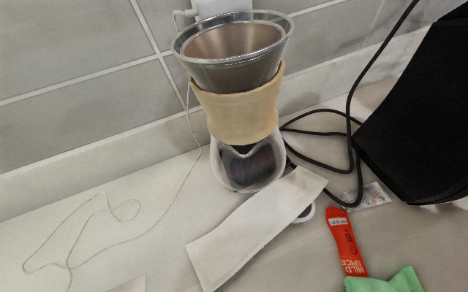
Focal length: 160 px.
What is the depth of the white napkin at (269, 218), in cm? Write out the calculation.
Physical size ≈ 23.9 cm
Opposite edges: (196, 272), (325, 178)
Size in pixels = √((325 − 196)² + (272 − 178)²) = 160 px
Distance = focal length × physical size ÷ size in pixels = 160 × 23.9 ÷ 160 = 23.9 cm
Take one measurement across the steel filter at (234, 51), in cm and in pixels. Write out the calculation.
Physical size ≈ 8.4 cm
Opposite edges: (180, 61), (287, 43)
Size in pixels = √((287 − 180)² + (61 − 43)²) = 109 px
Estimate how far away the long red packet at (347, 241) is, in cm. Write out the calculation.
Physical size ≈ 2.7 cm
Opposite edges: (337, 245), (355, 239)
Size in pixels = √((355 − 337)² + (245 − 239)²) = 19 px
Distance = focal length × physical size ÷ size in pixels = 160 × 2.7 ÷ 19 = 22.7 cm
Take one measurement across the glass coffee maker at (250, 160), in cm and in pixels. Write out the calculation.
Physical size ≈ 12.1 cm
Opposite edges: (211, 166), (285, 155)
Size in pixels = √((285 − 211)² + (166 − 155)²) = 75 px
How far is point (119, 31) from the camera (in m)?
0.20
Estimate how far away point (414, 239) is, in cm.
22.8
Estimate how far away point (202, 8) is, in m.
0.17
